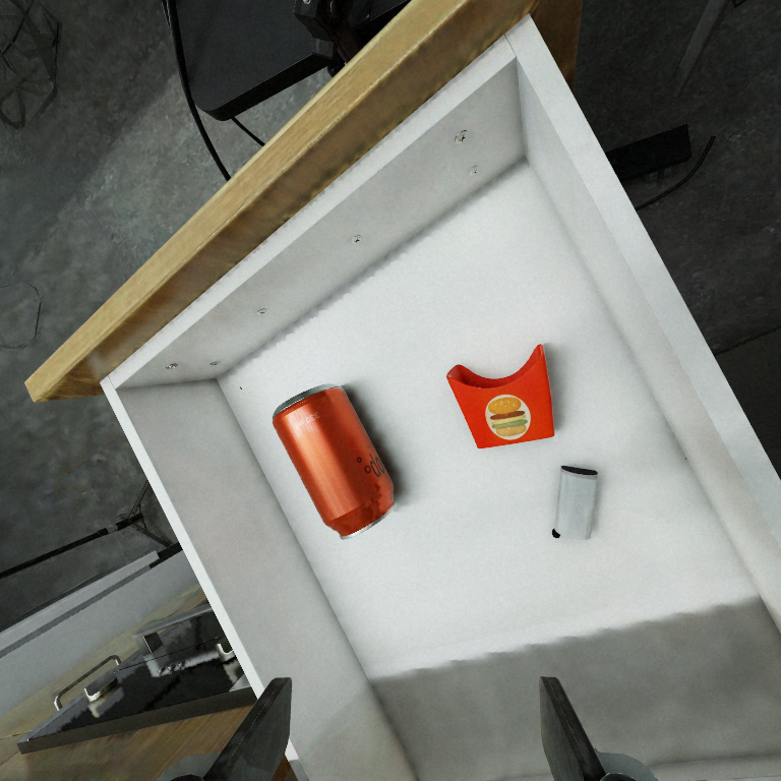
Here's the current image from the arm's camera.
Input: Looking at this picture, how long is the red soda can located at (x=322, y=411)?
(A) 12.0 centimetres (B) 7.3 centimetres
Output: A
Input: How far back from the lens is the red soda can located at (x=322, y=411)?
(A) 86.6 centimetres (B) 27.4 centimetres (C) 15.4 centimetres (D) 48.7 centimetres
Output: B
